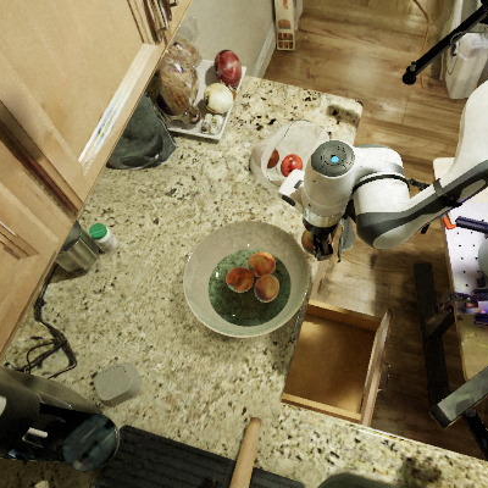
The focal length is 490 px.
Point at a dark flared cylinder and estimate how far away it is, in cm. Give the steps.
Pixel: (81, 449)
Edge pixels: (62, 442), (119, 442)
Span in pixels = 119 - 62 = 57 px
Real span ~ 11.2 cm
Distance = focal length * real span / span in pixels = 490 * 11.2 / 57 = 96.3 cm
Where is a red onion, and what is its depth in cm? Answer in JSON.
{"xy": [226, 65], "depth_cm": 139.3}
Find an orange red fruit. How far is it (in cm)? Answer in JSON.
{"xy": [240, 283], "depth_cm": 116.5}
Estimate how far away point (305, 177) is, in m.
0.83
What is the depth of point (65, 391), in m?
1.05
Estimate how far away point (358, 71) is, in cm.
274.0
